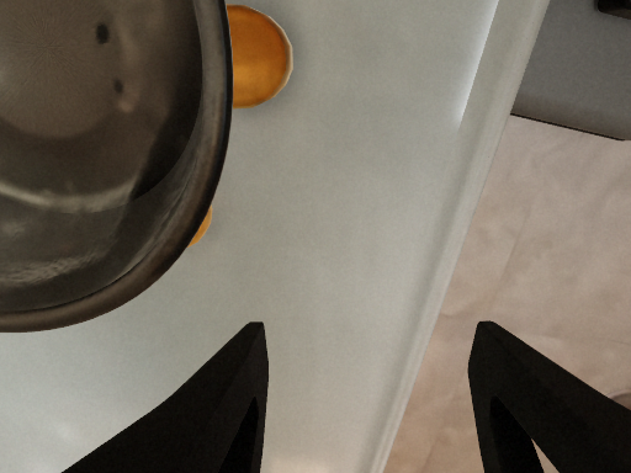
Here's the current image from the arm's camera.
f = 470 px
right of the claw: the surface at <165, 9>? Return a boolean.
False

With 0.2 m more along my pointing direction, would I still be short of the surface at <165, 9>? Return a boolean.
False

